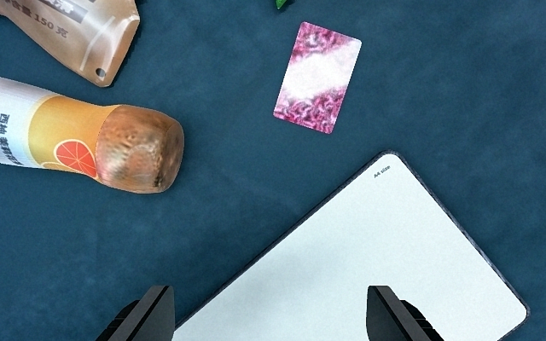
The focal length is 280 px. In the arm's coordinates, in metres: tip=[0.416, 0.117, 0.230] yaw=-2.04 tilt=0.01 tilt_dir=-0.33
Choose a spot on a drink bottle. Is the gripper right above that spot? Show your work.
Drink bottle: at (65, 141)
Where the gripper would land: (272, 207)
Error right in the image ≈ -0.146 m
Error up in the image ≈ 0.062 m
Image right, in the arm's axes = (cos(yaw), sin(yaw)) = (cos(-2.04), sin(-2.04)) = (-0.452, -0.892)
Image up, in the arm's axes = (-sin(yaw), cos(yaw)) = (0.892, -0.452)
Move = error right · image right + error up · image up = -0.146 · (-0.452, -0.892) + 0.062 · (0.892, -0.452) = (0.121, 0.102) m
New position = tip + move = (0.416, 0.117) + (0.121, 0.102) = (0.537, 0.219) m
Length of the move = √(0.121² + 0.102²) = 0.158 m
Lined up (within 0.02 m)? 0.158 ≥ 0.02, so no
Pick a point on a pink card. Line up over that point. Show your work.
Pink card: at (327, 57)
Where the gripper would land: (272, 207)
Error right in the image ≈ 0.048 m
Error up in the image ≈ 0.135 m
Image right, in the arm's axes = (cos(yaw), sin(yaw)) = (cos(-2.04), sin(-2.04)) = (-0.452, -0.892)
Image up, in the arm's axes = (-sin(yaw), cos(yaw)) = (0.892, -0.452)
Move = error right · image right + error up · image up = 0.048 · (-0.452, -0.892) + 0.135 · (0.892, -0.452) = (0.099, -0.104) m
New position = tip + move = (0.416, 0.117) + (0.099, -0.104) = (0.515, 0.013) m
Length of the move = √(0.099² + (-0.104)²) = 0.144 m
Lined up already (within 0.02 m)? 0.144 ≥ 0.02, so no
